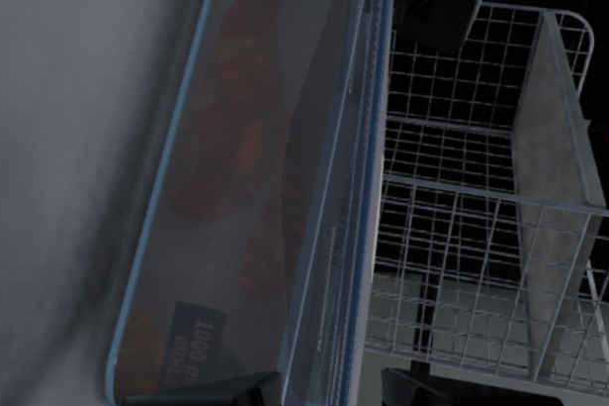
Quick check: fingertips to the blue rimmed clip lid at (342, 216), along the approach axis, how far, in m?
~0.020 metres.

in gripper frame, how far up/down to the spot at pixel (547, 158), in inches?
Up: 1.3 inches.

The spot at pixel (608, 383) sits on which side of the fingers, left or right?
Right.

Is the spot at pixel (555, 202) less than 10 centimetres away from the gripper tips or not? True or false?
False.

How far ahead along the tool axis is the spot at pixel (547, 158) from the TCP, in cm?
~37.0 centimetres.

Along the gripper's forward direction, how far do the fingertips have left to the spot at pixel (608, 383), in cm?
~24.2 centimetres.

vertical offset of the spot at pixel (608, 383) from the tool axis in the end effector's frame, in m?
Down: 0.108 metres.

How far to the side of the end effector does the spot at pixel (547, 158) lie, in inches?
Right: 7.4 inches.

